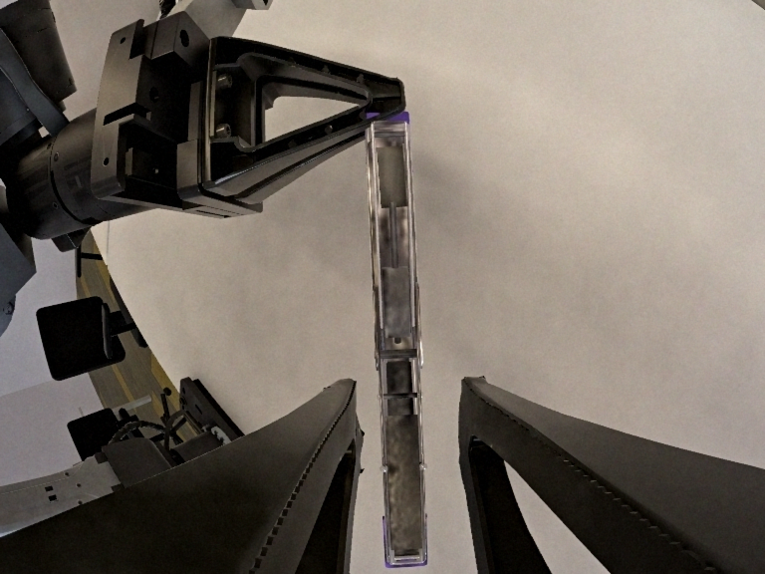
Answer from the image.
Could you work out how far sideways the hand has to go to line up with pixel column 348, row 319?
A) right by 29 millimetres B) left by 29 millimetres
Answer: B
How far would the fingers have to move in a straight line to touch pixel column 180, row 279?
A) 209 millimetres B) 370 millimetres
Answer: B
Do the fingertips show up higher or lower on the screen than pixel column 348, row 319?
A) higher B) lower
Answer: B
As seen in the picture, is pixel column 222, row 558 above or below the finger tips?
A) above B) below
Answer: B
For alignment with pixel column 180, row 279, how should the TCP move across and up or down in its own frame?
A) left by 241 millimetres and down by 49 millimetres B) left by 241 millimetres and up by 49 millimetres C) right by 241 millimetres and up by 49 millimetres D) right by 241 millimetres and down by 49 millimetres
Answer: A
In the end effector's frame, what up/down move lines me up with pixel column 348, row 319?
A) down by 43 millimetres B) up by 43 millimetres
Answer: A
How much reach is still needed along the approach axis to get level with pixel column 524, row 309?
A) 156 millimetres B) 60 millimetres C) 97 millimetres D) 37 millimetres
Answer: C
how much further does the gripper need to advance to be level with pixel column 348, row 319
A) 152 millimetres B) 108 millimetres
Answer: A
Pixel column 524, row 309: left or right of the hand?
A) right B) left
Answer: A
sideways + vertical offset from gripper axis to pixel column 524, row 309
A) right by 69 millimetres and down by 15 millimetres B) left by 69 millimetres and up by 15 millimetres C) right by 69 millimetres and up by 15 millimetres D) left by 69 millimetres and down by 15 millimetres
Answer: A
